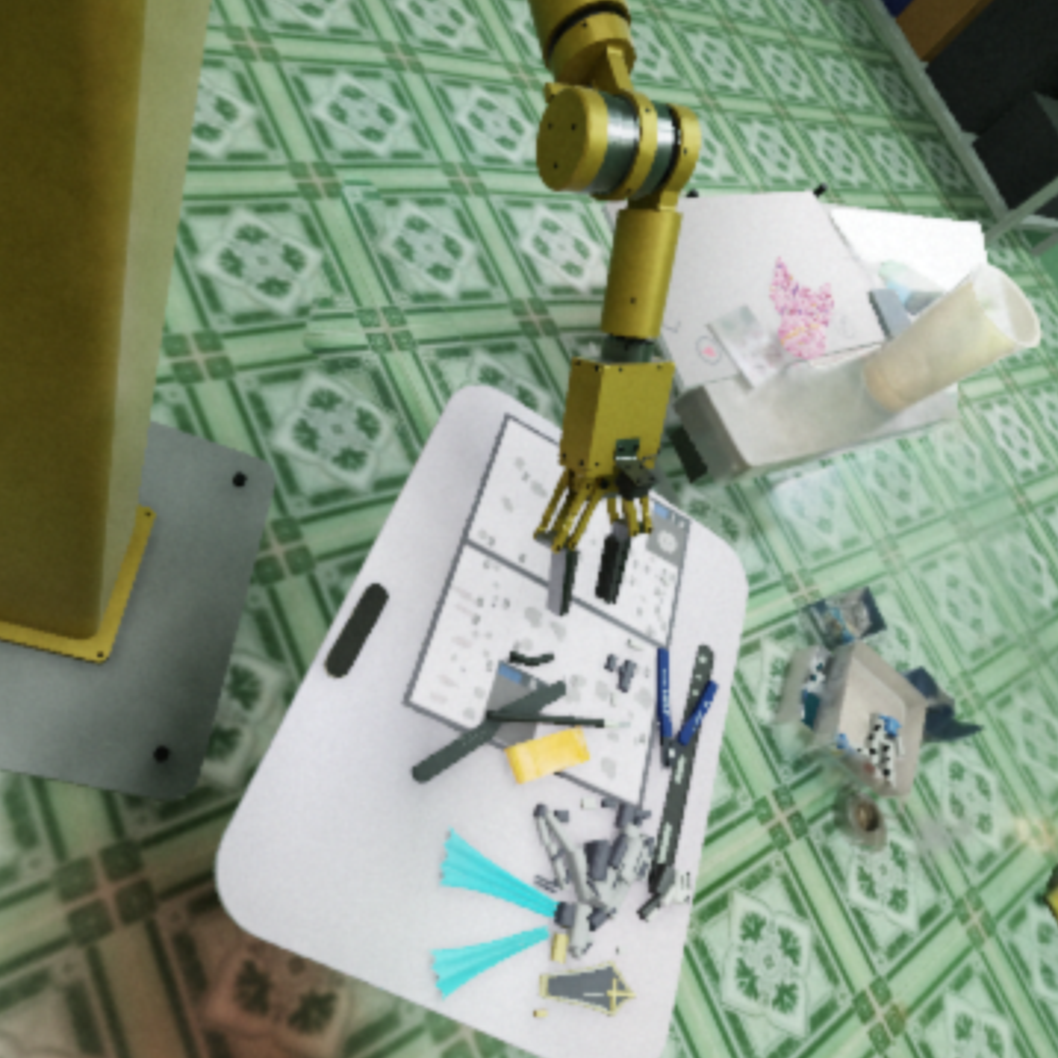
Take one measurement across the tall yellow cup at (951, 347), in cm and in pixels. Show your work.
True size ≈ 12.1 cm
Endpoints: (921, 315), (975, 373)
Size in pixels = √((975 − 921)² + (373 − 315)²) = 79 px
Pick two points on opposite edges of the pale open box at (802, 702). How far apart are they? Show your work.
True size ≈ 20.2 cm
Endpoints: (790, 654), (820, 774)
Size in pixels = √((820 − 790)² + (774 − 654)²) = 124 px
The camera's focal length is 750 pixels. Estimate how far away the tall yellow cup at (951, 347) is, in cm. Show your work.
Distance from the camera = focal length × true size / size in pixels = 750 × 12.1 / 79 = 114.9 cm
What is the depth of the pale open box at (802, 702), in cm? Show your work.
Distance from the camera = focal length × true size / size in pixels = 750 × 20.2 / 124 = 122.2 cm
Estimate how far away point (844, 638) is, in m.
1.318
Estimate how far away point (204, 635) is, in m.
0.870
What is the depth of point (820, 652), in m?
1.265
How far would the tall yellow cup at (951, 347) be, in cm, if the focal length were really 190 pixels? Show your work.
Distance from the camera = focal length × true size / size in pixels = 190 × 12.1 / 79 = 29.1 cm
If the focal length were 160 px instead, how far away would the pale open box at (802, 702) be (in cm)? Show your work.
Distance from the camera = focal length × true size / size in pixels = 160 × 20.2 / 124 = 26.1 cm
